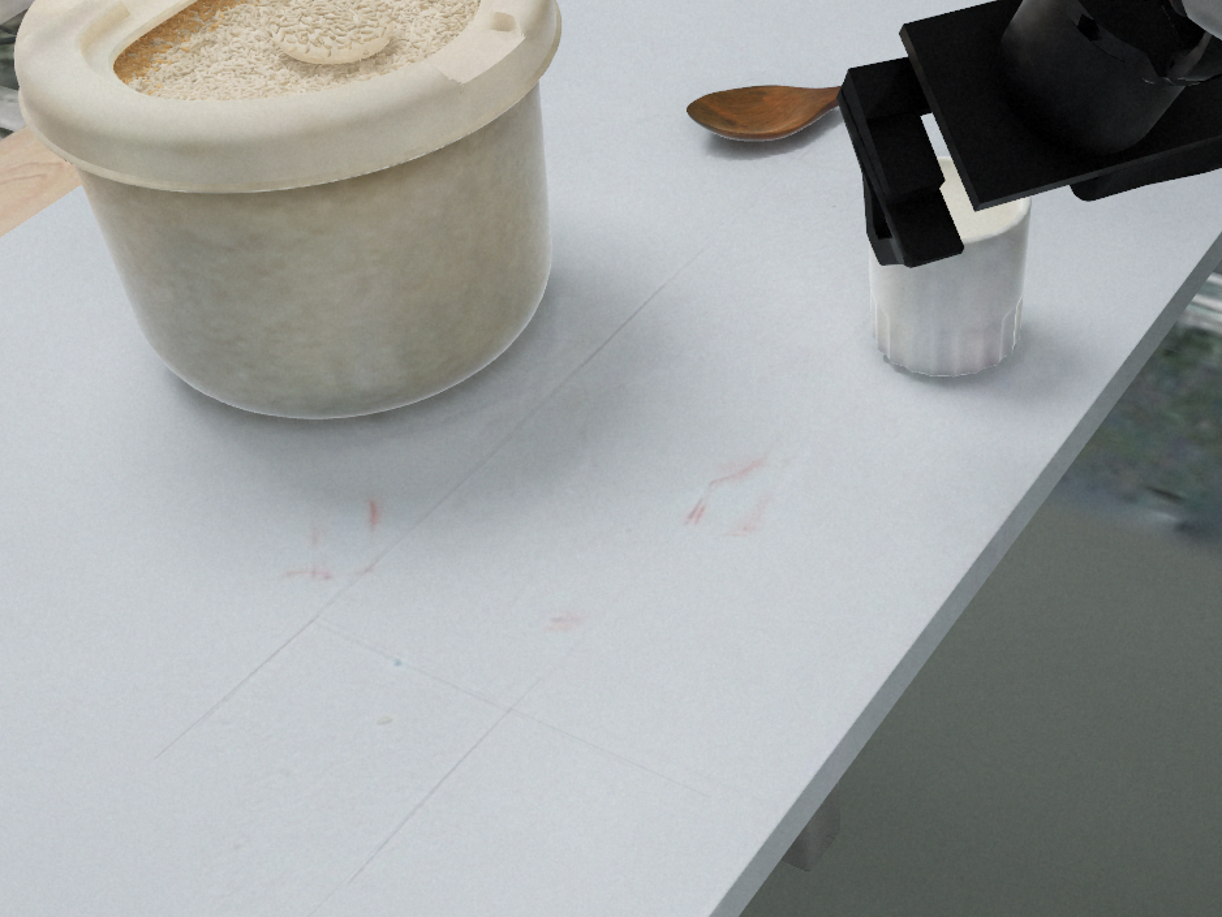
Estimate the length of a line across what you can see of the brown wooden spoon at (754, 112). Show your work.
Actual size ≈ 6.9 cm
Edges: (686, 112), (827, 112)
Size in the image = 827 - 686 = 141 px
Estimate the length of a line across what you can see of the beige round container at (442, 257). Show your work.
Actual size ≈ 18.7 cm
Edges: (19, 106), (540, 106)
Size in the image = 540 - 19 = 521 px
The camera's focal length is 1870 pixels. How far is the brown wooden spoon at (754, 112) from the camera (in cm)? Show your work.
Depth = focal length * actual size / size in the image = 1870 * 6.9 / 141 = 91.5 cm
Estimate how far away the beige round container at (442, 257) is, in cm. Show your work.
Depth = focal length * actual size / size in the image = 1870 * 18.7 / 521 = 67.1 cm
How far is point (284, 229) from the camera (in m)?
0.672
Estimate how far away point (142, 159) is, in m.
0.648
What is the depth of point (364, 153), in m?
0.649
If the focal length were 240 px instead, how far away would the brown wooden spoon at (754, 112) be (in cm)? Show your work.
Depth = focal length * actual size / size in the image = 240 * 6.9 / 141 = 11.7 cm
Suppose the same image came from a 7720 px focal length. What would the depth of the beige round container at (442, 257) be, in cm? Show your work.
Depth = focal length * actual size / size in the image = 7720 * 18.7 / 521 = 277.1 cm
